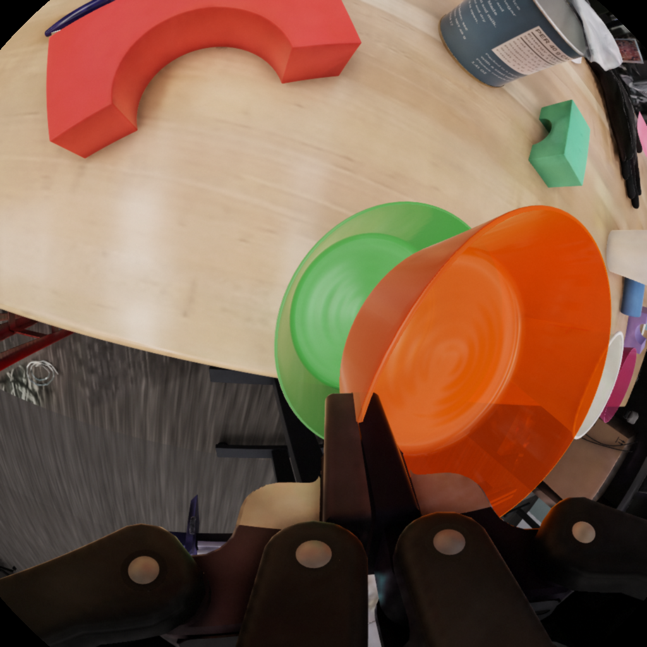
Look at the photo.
For a straight-on approach to the grey can, shift the end effector 10.1 cm right and 19.0 cm up.
For the fingertips to be even with the green block near (568,130), the arm must advance 10.8 cm.
Along its own axes, the gripper should go toward the green block near (568,130) by 18.5 cm right and 15.5 cm up.
The approach depth from the fingertips to the grey can is about 8.4 cm.
